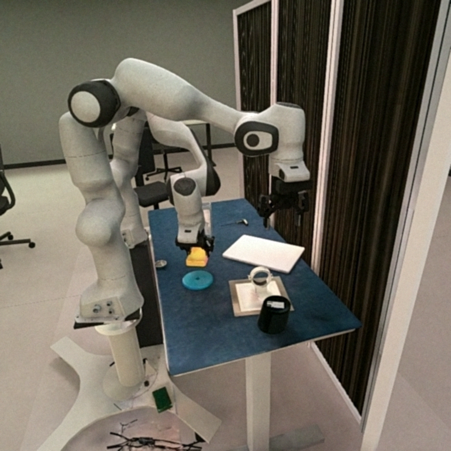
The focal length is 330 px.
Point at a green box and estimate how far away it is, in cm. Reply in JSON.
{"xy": [160, 400], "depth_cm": 145.2}
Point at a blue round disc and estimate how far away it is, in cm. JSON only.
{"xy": [205, 279], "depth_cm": 122.7}
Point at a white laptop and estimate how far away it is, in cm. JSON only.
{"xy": [245, 248], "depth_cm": 141.4}
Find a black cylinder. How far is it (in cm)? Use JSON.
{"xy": [272, 310], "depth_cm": 94.2}
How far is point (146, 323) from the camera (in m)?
1.708
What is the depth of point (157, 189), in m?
2.988
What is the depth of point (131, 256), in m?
1.532
